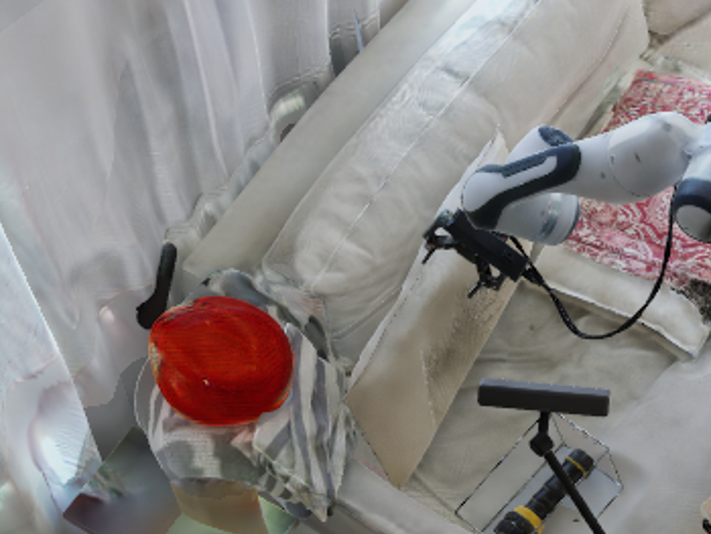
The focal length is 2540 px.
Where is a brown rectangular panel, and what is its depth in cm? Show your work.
Pixel: (240, 498)
Edges: (174, 492), (263, 514)
Size in pixels = sqrt((263 - 174)**2 + (514 - 492)**2) = 92 px
Physical size ~ 14.9 cm
Distance from the camera = focal length * physical size / size in pixels = 2540 * 14.9 / 92 = 411.4 cm
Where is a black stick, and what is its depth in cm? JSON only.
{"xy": [165, 269], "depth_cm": 423.4}
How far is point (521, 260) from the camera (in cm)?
392.9
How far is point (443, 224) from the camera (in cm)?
401.7
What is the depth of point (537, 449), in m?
3.37
